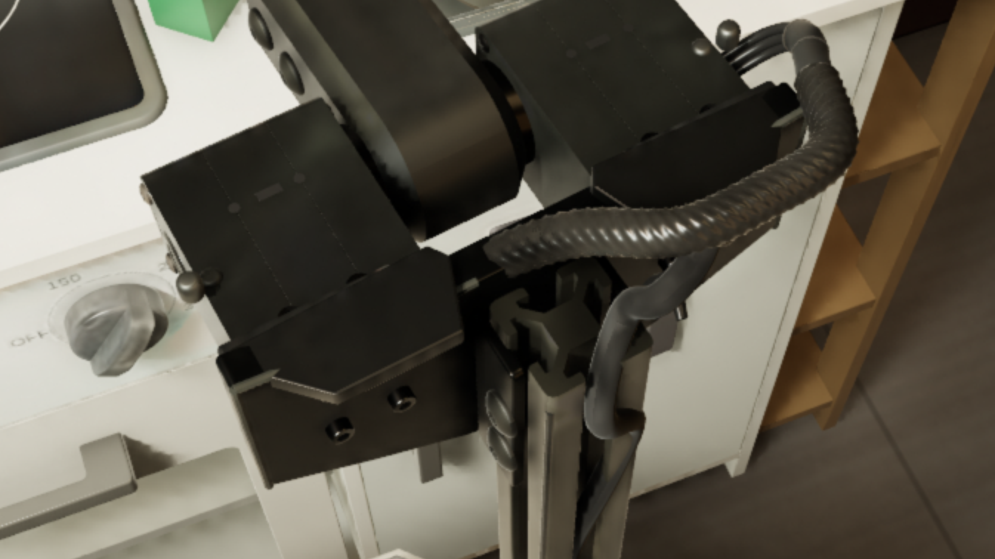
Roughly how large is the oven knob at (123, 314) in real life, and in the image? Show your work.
True size ~ 4.2 cm
Opposite edges: (79, 357), (152, 288)
Size in pixels = sqrt((152 - 79)**2 + (357 - 288)**2) = 100 px
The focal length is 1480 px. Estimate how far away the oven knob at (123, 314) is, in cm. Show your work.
Depth = focal length * true size / size in pixels = 1480 * 4.2 / 100 = 62.2 cm
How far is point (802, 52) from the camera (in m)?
0.243
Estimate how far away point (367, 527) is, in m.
0.902
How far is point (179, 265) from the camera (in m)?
0.250
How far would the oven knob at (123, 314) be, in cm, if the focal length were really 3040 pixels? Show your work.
Depth = focal length * true size / size in pixels = 3040 * 4.2 / 100 = 127.7 cm
